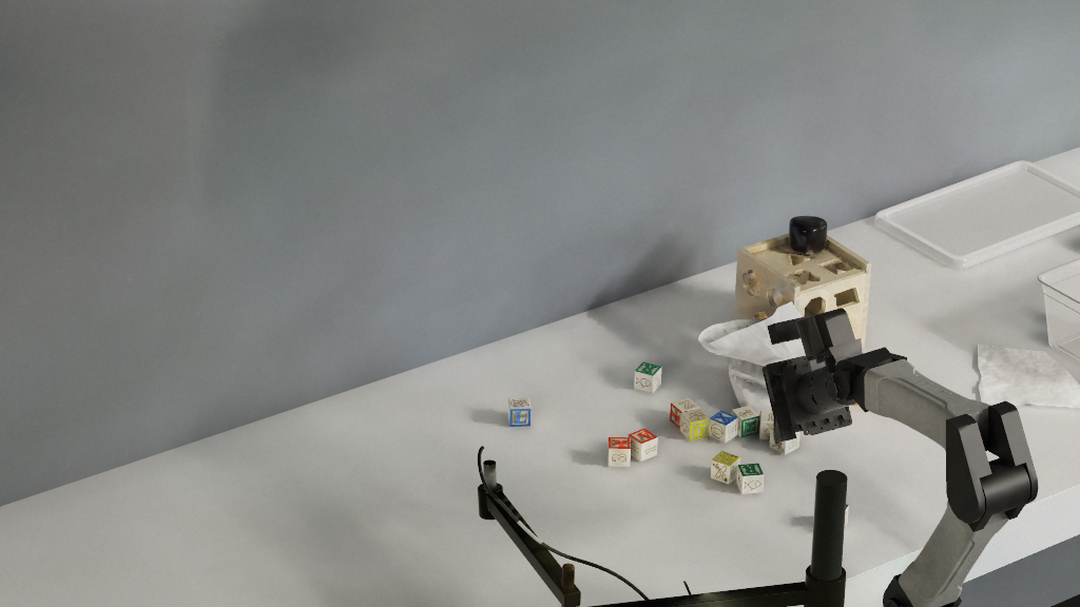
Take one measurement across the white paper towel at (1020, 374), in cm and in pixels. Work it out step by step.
True size ≈ 13.4 cm
Edges: (980, 373), (1073, 377)
Apparent size = √((1073 − 980)² + (377 − 373)²) = 93 px
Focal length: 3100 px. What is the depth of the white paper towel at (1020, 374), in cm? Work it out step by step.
Distance = focal length × true size / apparent size = 3100 × 13.4 / 93 = 446.7 cm
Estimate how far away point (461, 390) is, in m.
4.454
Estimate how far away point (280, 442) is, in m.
4.323
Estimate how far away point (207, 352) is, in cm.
426.5
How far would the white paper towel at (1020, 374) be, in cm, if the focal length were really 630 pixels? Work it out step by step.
Distance = focal length × true size / apparent size = 630 × 13.4 / 93 = 90.8 cm
